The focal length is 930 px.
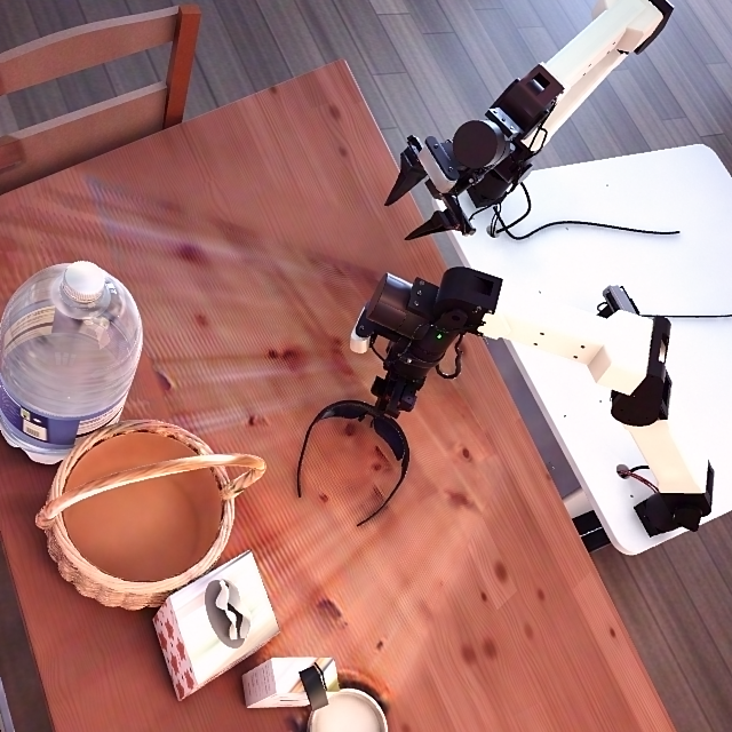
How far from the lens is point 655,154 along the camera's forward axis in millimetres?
1847

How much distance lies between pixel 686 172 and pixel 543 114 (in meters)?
0.75

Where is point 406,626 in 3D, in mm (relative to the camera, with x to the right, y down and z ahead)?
(53, 342, 1216)

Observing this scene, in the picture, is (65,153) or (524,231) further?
(524,231)

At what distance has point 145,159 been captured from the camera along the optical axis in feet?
4.65

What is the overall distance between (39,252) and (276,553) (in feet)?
1.73

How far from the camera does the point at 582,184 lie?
1.73 metres

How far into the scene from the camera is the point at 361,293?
144.5 cm

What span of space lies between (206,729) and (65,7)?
2.07 m

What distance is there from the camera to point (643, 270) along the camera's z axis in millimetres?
1675

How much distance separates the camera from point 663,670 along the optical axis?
7.193 ft

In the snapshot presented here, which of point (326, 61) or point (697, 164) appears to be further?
point (326, 61)

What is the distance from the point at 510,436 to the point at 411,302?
1.320 feet

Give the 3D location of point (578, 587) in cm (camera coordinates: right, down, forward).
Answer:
(30.6, 31.9, 133.8)

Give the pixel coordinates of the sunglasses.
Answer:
(339,410)

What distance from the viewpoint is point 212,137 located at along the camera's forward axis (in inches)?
58.39

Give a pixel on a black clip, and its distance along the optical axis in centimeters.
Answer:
(310, 685), 100.4 centimeters

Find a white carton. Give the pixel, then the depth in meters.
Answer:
(284, 677), 1.005 meters

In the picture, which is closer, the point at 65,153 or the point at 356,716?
the point at 356,716

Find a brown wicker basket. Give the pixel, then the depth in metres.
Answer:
(120, 550), 1.113 metres

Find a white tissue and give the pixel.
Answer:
(221, 602)

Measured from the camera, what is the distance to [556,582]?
1.33 m
